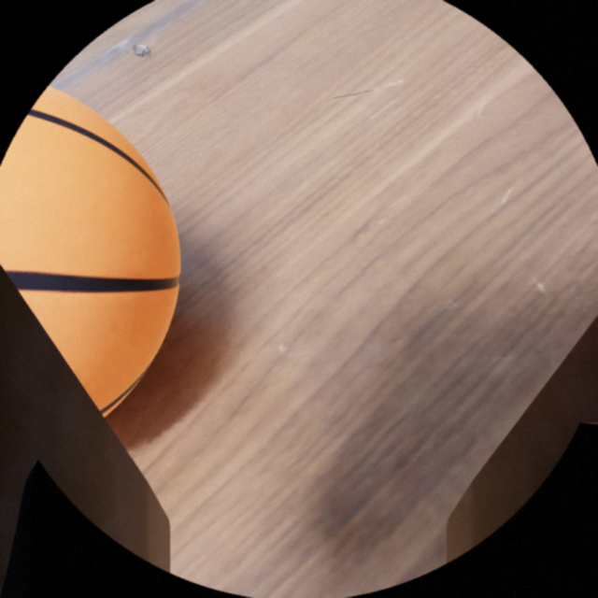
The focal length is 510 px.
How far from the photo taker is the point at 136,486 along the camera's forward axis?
76 millimetres

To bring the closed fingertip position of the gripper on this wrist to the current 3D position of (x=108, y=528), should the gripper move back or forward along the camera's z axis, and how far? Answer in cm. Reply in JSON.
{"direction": "back", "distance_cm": 2.9}

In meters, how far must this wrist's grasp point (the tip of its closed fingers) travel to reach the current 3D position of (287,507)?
0.06

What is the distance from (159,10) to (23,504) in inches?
17.90

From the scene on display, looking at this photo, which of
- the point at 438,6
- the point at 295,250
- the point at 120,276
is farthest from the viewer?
the point at 438,6

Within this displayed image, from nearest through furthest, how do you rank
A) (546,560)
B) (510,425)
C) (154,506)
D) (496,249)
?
1. (546,560)
2. (154,506)
3. (510,425)
4. (496,249)

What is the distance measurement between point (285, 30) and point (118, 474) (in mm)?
328

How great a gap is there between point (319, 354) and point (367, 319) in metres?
0.02

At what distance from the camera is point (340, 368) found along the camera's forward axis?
177 millimetres

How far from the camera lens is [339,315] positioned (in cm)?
19.0

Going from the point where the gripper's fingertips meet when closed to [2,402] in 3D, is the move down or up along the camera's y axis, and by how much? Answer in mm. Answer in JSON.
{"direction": "up", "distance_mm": 37}

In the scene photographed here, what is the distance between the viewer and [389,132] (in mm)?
247

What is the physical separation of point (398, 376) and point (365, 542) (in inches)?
2.06

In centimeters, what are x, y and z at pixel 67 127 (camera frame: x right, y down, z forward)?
(-5.8, -4.3, 12.9)

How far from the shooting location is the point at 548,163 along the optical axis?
0.696 ft

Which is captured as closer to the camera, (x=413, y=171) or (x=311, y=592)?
(x=311, y=592)

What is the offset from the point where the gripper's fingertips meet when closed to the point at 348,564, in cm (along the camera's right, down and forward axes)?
(1.2, 2.7, 4.5)

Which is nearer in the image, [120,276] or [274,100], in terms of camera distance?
[120,276]

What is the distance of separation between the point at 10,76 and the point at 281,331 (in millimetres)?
178

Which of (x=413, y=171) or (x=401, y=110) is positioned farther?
(x=401, y=110)

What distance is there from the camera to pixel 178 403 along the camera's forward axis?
7.22 inches

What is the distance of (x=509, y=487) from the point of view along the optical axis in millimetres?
69

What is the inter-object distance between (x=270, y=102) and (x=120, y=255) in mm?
187

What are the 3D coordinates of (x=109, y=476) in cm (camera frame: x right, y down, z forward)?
(-2.5, 2.3, 6.7)

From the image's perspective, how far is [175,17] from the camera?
382 millimetres

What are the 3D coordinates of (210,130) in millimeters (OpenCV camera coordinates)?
(-49, -93, 282)

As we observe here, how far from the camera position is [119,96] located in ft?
1.08
